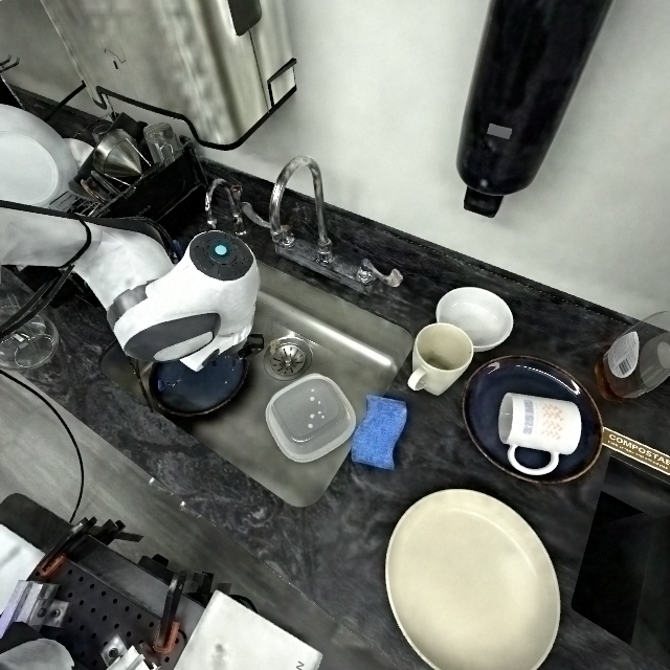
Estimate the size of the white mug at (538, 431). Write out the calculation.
Actual size ≈ 11.8 cm
Edges: (532, 475), (543, 398)
Apparent size = √((543 − 532)² + (475 − 398)²) = 78 px
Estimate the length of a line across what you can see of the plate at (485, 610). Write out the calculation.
Actual size ≈ 22.7 cm
Edges: (385, 579), (556, 579)
Apparent size = 556 − 385 = 171 px
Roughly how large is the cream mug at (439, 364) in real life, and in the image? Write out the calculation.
Actual size ≈ 13.1 cm
Edges: (433, 394), (449, 323)
Apparent size = √((449 − 433)² + (394 − 323)²) = 73 px
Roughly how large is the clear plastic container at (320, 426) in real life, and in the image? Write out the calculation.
Actual size ≈ 17.6 cm
Edges: (274, 438), (346, 397)
Apparent size = √((346 − 274)² + (438 − 397)²) = 83 px
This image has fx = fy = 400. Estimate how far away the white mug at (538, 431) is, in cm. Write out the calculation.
Distance from the camera = focal length × actual size ÷ apparent size = 400 × 11.8 ÷ 78 = 60.5 cm
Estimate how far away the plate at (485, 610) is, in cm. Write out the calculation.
Distance from the camera = focal length × actual size ÷ apparent size = 400 × 22.7 ÷ 171 = 53.1 cm
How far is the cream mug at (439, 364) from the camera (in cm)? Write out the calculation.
Distance from the camera = focal length × actual size ÷ apparent size = 400 × 13.1 ÷ 73 = 71.8 cm
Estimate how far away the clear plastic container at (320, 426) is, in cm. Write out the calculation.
Distance from the camera = focal length × actual size ÷ apparent size = 400 × 17.6 ÷ 83 = 84.8 cm
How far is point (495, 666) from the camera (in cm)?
49.2
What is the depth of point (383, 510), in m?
0.613
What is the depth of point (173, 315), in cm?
43.4
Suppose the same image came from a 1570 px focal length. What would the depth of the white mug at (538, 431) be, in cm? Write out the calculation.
Distance from the camera = focal length × actual size ÷ apparent size = 1570 × 11.8 ÷ 78 = 237.5 cm
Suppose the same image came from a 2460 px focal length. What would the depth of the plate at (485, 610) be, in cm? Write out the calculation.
Distance from the camera = focal length × actual size ÷ apparent size = 2460 × 22.7 ÷ 171 = 326.6 cm
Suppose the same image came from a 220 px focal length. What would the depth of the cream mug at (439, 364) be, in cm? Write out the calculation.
Distance from the camera = focal length × actual size ÷ apparent size = 220 × 13.1 ÷ 73 = 39.5 cm
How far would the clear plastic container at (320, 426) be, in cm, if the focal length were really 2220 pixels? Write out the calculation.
Distance from the camera = focal length × actual size ÷ apparent size = 2220 × 17.6 ÷ 83 = 470.7 cm
